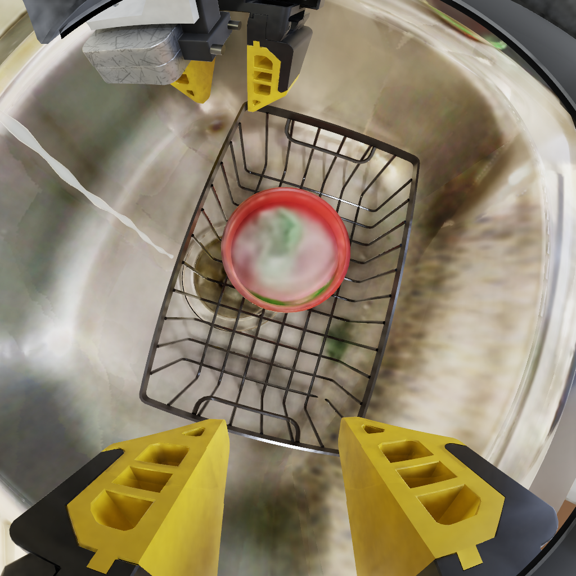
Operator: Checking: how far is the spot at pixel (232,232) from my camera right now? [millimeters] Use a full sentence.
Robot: In this image, the depth of the spot at pixel (232,232) is roughly 270 mm.
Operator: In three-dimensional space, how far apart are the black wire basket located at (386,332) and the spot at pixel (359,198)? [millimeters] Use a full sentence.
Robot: The vector from the black wire basket located at (386,332) to the spot at pixel (359,198) has a length of 169 mm.
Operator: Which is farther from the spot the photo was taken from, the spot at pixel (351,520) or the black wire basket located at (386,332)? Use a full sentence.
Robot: Out of the spot at pixel (351,520) and the black wire basket located at (386,332), the one further from the camera is the black wire basket located at (386,332).
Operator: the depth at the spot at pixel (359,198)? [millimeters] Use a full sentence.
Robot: The z-distance from the camera to the spot at pixel (359,198) is 319 mm.
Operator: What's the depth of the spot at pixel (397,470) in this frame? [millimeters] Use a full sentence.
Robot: The distance from the camera to the spot at pixel (397,470) is 54 mm.
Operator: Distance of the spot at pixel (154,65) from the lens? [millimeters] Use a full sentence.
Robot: Looking through the camera, the spot at pixel (154,65) is about 81 mm away.
